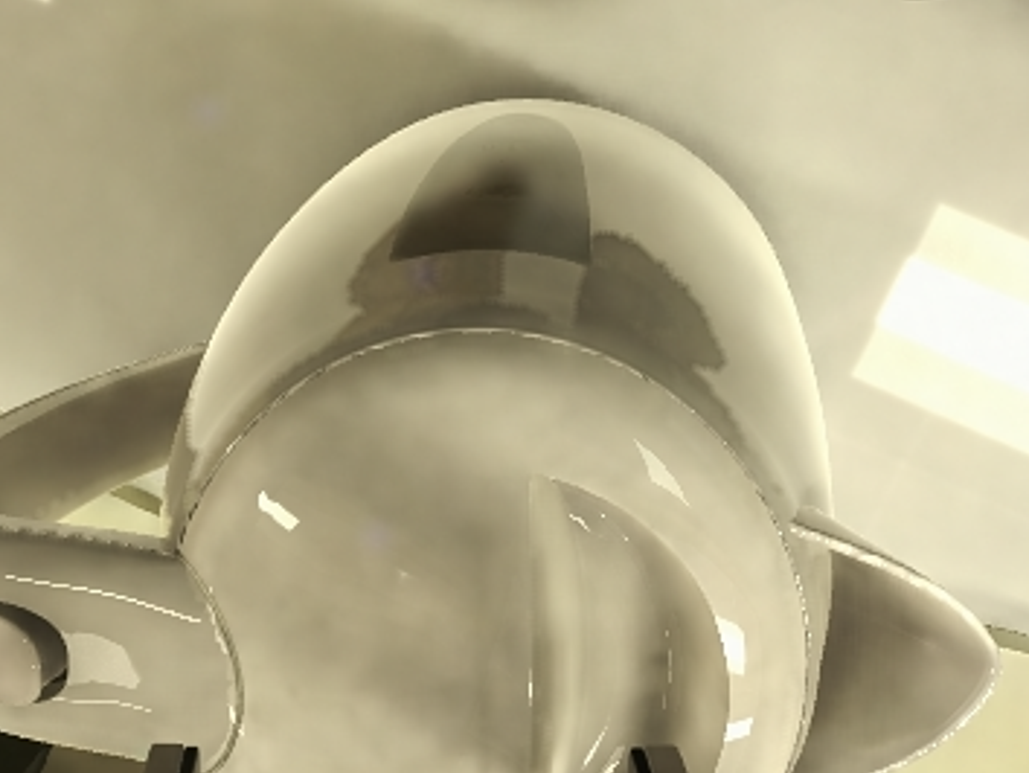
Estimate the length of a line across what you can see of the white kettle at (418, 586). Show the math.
Actual size ≈ 14.4 cm
Opposite edges: (130, 758), (810, 355)
Apparent size = √((810 − 130)² + (758 − 355)²) = 790 px
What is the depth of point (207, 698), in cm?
21.2
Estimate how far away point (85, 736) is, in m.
0.22
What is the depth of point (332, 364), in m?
0.21
